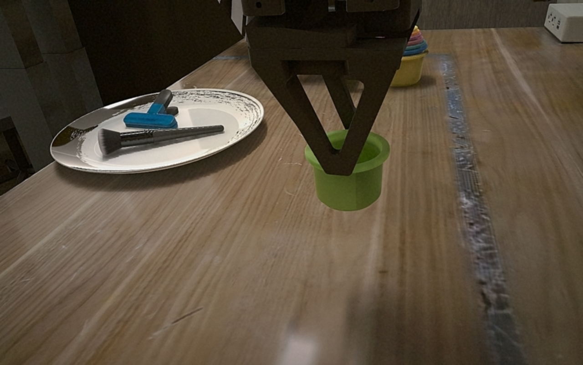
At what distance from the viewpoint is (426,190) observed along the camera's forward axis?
39.2 cm

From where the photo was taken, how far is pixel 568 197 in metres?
0.364

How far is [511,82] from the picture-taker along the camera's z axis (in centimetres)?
61.9

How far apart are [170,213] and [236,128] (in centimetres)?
18.0

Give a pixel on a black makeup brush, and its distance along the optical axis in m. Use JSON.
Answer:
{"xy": [120, 141], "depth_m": 0.499}

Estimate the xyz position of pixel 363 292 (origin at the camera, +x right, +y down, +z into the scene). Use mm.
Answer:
(49, 75, 289)

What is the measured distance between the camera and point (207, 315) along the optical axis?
28.4 centimetres

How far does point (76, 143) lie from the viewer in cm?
53.3

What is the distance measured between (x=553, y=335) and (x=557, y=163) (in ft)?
0.738

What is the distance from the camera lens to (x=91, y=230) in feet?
1.252

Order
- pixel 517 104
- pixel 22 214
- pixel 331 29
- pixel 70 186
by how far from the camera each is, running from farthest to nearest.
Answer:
pixel 517 104
pixel 70 186
pixel 22 214
pixel 331 29

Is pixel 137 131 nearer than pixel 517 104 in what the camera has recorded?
Yes

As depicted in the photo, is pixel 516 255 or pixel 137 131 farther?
pixel 137 131

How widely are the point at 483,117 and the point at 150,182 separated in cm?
39.8

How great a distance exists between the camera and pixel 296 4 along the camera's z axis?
7.92 inches

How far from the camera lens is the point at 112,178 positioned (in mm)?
465

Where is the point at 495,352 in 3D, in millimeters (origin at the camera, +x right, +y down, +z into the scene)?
(116, 96, 242)

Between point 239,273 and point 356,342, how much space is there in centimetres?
10.3
